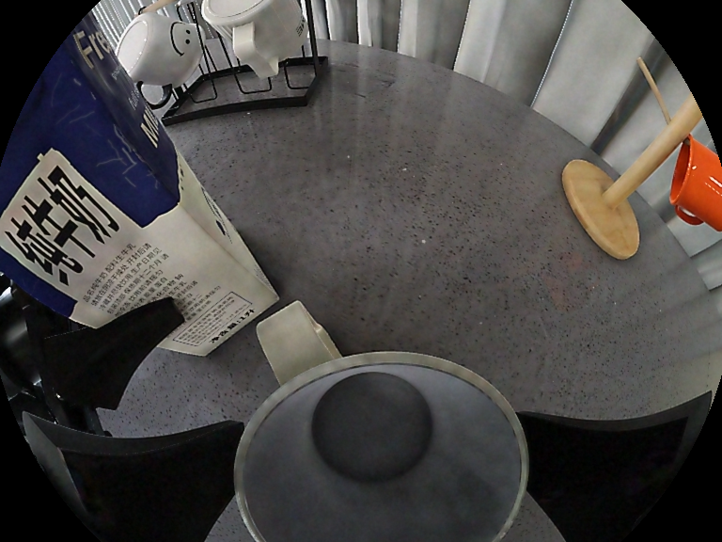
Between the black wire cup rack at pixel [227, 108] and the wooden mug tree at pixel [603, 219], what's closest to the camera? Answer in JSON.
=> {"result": "wooden mug tree"}
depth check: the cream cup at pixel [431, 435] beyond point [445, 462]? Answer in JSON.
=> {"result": true}
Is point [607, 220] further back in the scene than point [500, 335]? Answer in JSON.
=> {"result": true}
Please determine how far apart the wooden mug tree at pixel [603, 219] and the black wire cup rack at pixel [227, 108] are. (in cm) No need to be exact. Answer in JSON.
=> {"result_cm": 44}
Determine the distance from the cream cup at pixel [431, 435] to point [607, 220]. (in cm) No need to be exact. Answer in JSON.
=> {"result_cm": 27}
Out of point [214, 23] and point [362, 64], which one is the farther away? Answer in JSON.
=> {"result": "point [362, 64]"}
